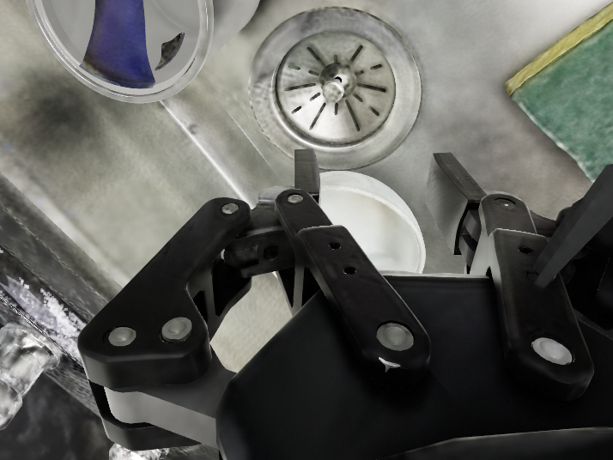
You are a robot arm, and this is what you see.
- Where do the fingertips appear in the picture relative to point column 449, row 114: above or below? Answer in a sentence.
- The fingertips appear below point column 449, row 114 in the picture.
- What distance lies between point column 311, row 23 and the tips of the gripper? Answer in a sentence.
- The straight-line distance between the gripper tips and point column 311, row 23 is 14.9cm.
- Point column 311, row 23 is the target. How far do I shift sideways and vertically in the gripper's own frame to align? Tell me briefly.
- Shift 1.9cm to the left and 3.6cm up.
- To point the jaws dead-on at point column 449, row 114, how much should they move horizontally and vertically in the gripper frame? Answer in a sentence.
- It's 7.5cm to the right and 1.8cm down in the gripper's frame.
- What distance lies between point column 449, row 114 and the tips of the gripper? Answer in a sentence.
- The straight-line distance between the gripper tips and point column 449, row 114 is 14.8cm.
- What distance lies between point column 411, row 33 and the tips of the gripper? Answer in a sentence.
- The straight-line distance between the gripper tips and point column 411, row 33 is 13.8cm.
